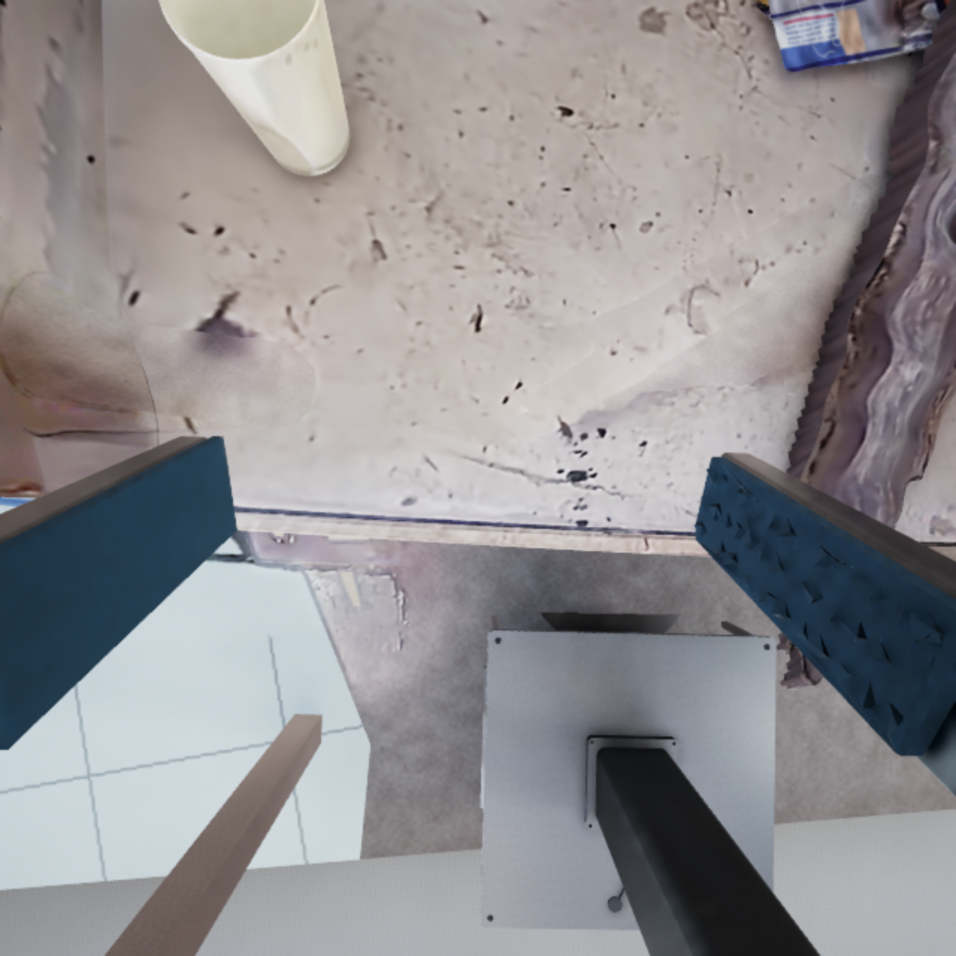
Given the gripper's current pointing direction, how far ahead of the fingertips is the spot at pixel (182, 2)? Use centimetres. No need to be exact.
I'd say 25 centimeters.

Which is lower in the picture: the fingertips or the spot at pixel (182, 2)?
In the picture, the fingertips appear lower than the spot at pixel (182, 2).

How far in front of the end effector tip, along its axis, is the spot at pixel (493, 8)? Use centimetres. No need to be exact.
Still 37 centimeters.

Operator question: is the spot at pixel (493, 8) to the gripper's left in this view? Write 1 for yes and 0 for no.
0

